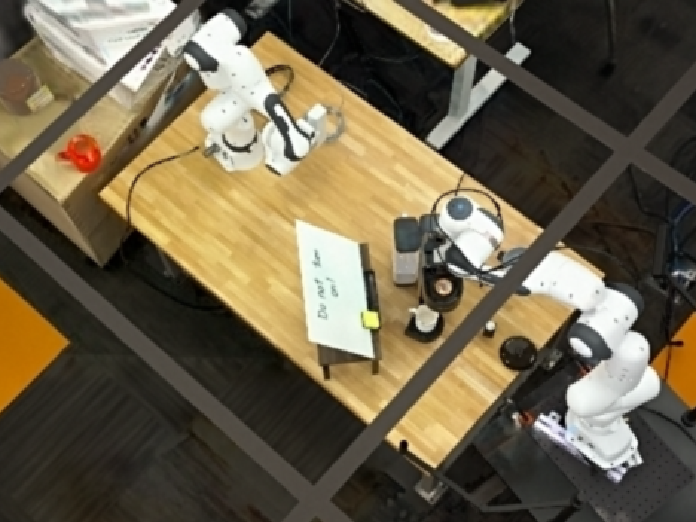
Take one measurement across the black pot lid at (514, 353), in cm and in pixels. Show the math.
Real size ≈ 12.3 cm
Edges: (499, 353), (537, 353)
Size in the image = 537 - 499 = 38 px
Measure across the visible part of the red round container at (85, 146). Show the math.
Real size ≈ 13.0 cm
Edges: (68, 144), (95, 170)
Size in the image = √((95 - 68)² + (170 - 144)²) = 37 px
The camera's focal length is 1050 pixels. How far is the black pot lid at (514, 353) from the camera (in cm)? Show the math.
Distance from the camera = focal length · real size / size in the image = 1050 · 12.3 / 38 = 339.9 cm
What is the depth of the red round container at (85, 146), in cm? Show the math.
Distance from the camera = focal length · real size / size in the image = 1050 · 13.0 / 37 = 368.9 cm
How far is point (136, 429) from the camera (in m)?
4.241
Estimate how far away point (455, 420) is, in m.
3.379
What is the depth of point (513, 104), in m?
4.615
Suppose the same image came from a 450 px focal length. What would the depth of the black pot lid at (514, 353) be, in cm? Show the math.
Distance from the camera = focal length · real size / size in the image = 450 · 12.3 / 38 = 145.7 cm
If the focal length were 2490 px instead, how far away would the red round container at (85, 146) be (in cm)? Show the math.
Distance from the camera = focal length · real size / size in the image = 2490 · 13.0 / 37 = 874.9 cm
